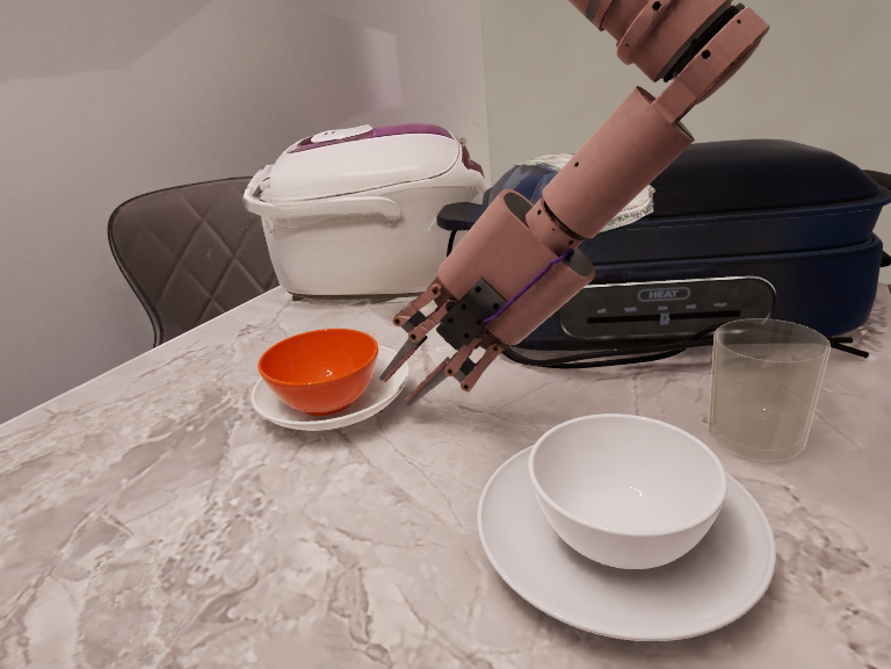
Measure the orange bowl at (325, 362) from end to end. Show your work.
True size ≈ 10.5 cm
Endpoints: (258, 372), (373, 372)
Apparent size = 373 - 258 = 115 px
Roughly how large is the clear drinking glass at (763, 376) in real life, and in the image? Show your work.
True size ≈ 11.1 cm
Endpoints: (743, 457), (778, 319)
Apparent size = √((778 - 743)² + (457 - 319)²) = 142 px
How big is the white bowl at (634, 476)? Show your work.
True size ≈ 11.2 cm
Endpoints: (535, 443), (708, 530)
Apparent size = √((708 - 535)² + (530 - 443)²) = 194 px
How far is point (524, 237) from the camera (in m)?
0.39
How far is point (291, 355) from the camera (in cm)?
58.3
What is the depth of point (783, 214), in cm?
51.1
